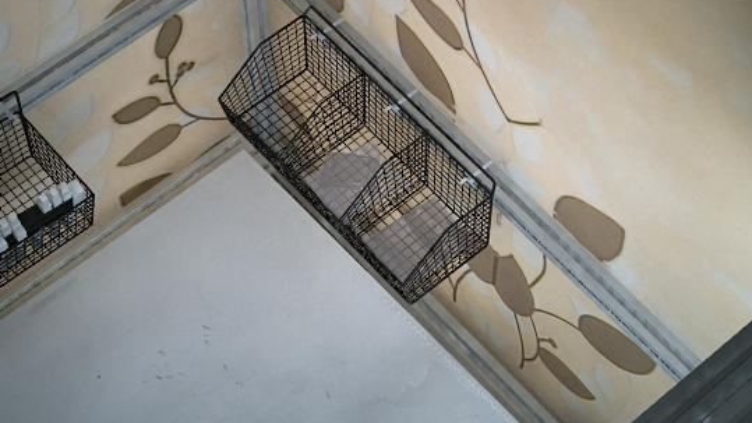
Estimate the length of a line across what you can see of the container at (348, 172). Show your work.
Actual size: about 4.8 cm
Edges: (347, 189), (350, 153)
Size in pixels = sqrt((350 - 347)^2 + (189 - 153)^2) = 36 px
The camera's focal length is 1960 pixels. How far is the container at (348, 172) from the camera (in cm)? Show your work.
Depth = focal length * actual size / size in pixels = 1960 * 4.8 / 36 = 261.3 cm
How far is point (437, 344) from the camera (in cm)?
272.3
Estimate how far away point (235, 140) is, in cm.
290.1
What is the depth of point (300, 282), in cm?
276.7
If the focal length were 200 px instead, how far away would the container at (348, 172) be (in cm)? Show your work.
Depth = focal length * actual size / size in pixels = 200 * 4.8 / 36 = 26.7 cm
